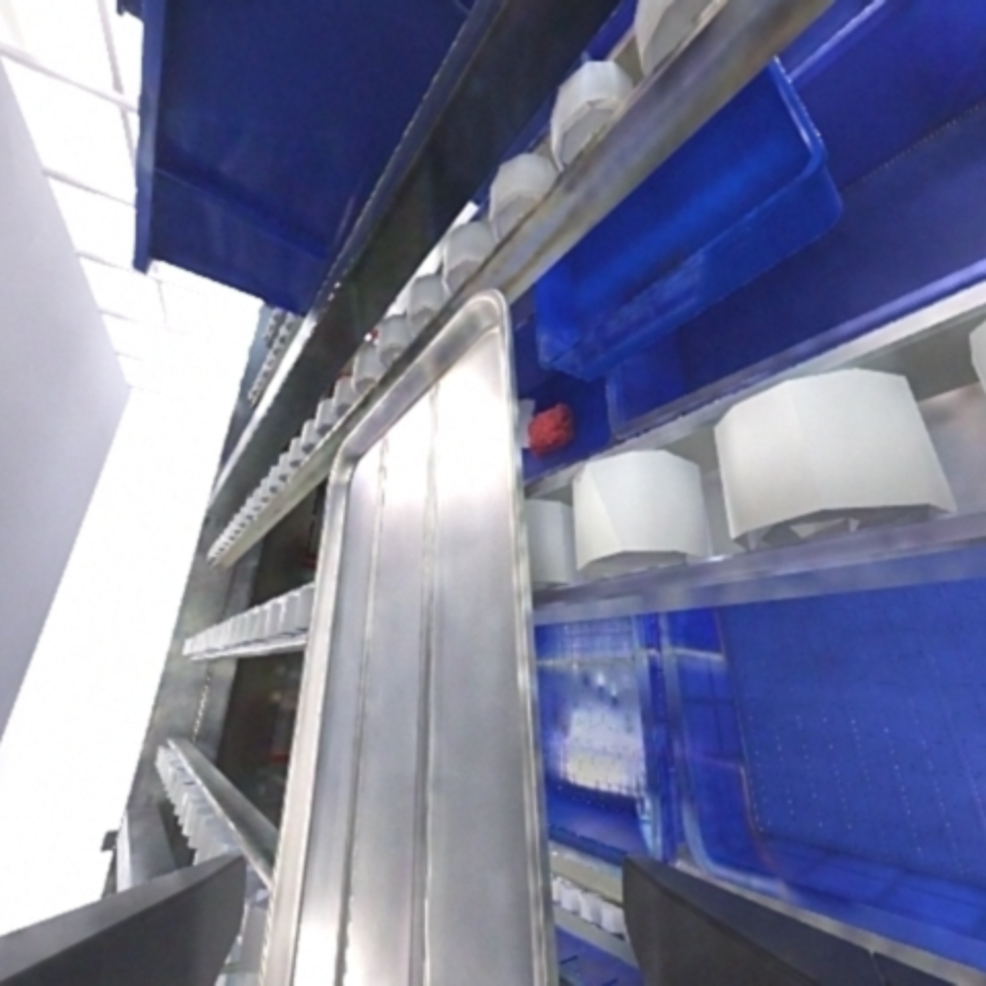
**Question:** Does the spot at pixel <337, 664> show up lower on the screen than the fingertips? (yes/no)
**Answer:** No

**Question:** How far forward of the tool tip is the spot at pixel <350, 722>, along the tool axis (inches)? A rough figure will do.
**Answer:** 4 inches

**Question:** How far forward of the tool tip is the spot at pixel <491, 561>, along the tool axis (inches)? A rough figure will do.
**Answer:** 2 inches

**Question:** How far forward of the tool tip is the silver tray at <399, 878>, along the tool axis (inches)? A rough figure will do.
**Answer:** 2 inches

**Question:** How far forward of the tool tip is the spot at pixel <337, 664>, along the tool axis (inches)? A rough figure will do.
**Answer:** 5 inches

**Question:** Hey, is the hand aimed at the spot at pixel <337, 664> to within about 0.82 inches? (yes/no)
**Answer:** No

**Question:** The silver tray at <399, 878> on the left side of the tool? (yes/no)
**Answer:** Yes

